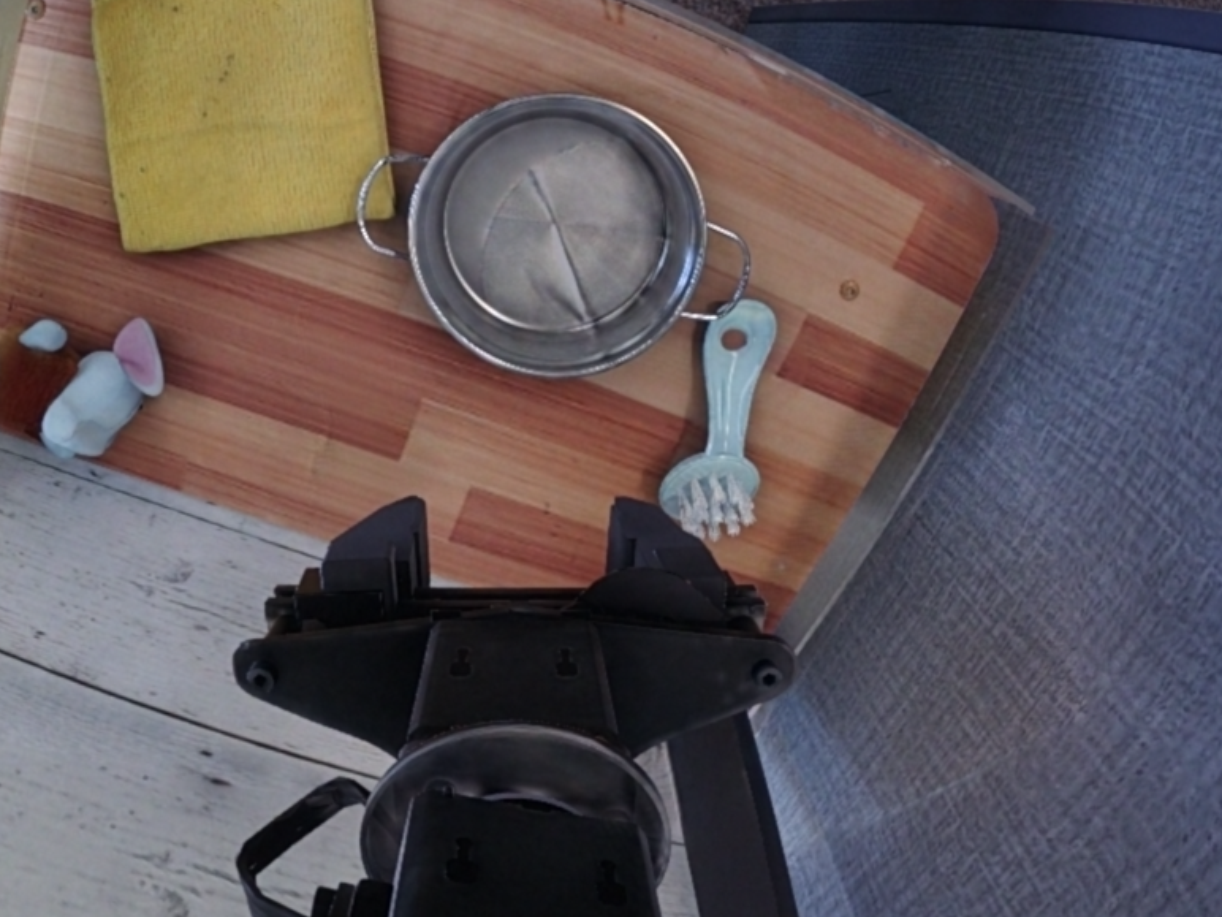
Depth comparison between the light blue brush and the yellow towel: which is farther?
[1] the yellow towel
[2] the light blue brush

[2]

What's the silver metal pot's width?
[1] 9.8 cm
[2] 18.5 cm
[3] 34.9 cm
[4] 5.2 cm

[1]

